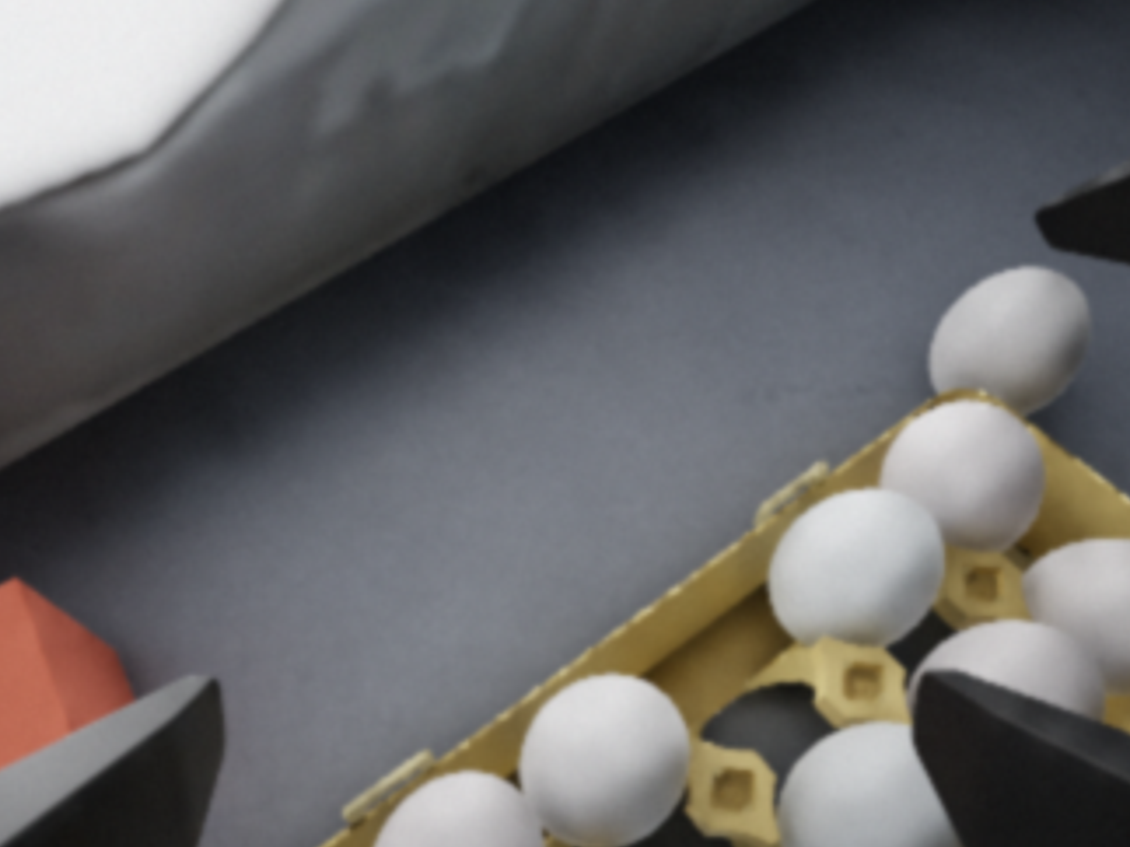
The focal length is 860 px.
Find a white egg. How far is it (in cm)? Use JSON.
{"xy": [571, 775], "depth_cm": 19.2}
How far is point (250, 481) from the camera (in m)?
0.297
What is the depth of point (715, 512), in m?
0.276
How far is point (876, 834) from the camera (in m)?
0.180
